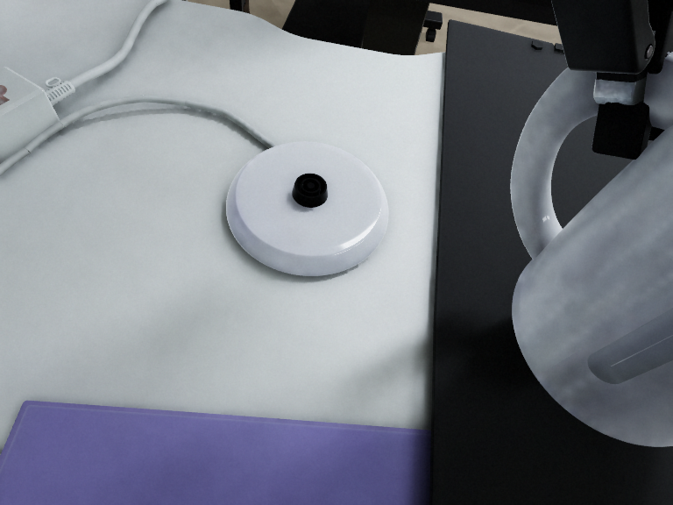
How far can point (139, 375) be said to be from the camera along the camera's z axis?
28.0cm

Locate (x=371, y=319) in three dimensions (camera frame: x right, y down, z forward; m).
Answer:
(0.026, 0.050, 0.321)

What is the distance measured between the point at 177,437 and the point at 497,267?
0.260 m

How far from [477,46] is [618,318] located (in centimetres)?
43.1

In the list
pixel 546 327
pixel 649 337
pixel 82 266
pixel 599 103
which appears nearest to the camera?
pixel 649 337

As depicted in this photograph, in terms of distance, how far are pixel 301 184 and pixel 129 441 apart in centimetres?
21.1

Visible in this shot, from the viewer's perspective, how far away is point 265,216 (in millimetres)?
337

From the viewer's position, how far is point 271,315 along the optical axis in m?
0.313

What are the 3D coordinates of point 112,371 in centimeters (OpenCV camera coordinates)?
(-14.5, 7.7, 28.0)

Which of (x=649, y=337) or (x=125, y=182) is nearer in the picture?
(x=649, y=337)

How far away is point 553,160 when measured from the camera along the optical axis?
0.250 m

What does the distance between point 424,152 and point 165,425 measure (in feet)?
1.055

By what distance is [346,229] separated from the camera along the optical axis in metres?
0.339

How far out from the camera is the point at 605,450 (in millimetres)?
278

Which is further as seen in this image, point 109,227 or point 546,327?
point 109,227

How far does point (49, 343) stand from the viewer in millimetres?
285

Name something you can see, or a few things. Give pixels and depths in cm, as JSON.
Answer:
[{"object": "power cable", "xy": [146, 8], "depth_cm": 46.8}, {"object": "kettle cord", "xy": [129, 100], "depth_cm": 39.6}]

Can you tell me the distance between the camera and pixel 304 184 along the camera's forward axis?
35.1 centimetres
